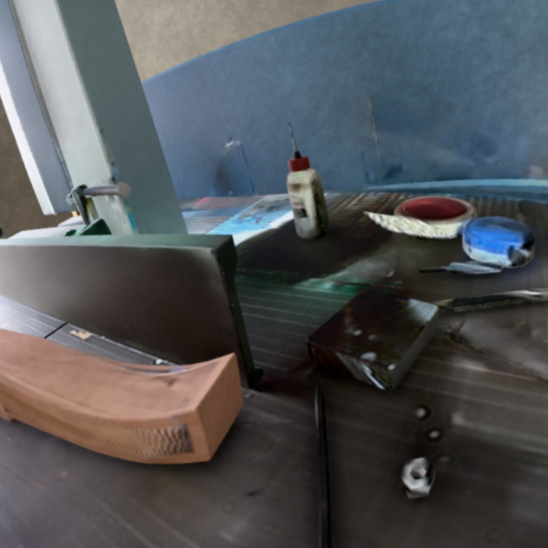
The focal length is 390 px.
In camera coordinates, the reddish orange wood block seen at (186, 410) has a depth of 16.4 centimetres.
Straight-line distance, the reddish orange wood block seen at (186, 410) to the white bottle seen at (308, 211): 30.4 centimetres.
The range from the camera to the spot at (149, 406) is 17.9 centimetres.
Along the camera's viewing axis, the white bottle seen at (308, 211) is 42.7 centimetres out.
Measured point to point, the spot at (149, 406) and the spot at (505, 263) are 30.1 centimetres apart.
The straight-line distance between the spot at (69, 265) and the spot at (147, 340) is 10.5 centimetres.
